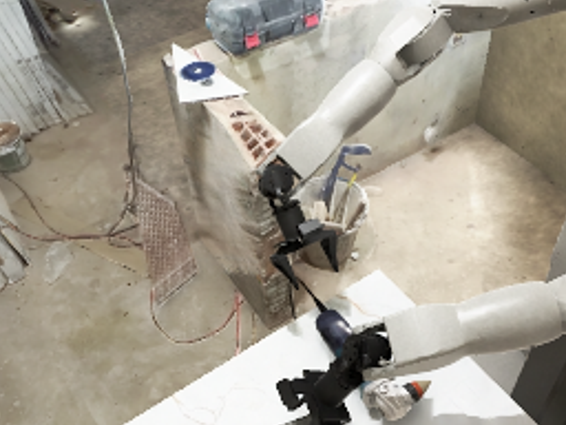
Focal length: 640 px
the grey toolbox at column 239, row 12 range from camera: 2.01 m
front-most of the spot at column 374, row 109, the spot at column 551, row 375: the spot at column 374, row 109
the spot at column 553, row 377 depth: 1.59 m
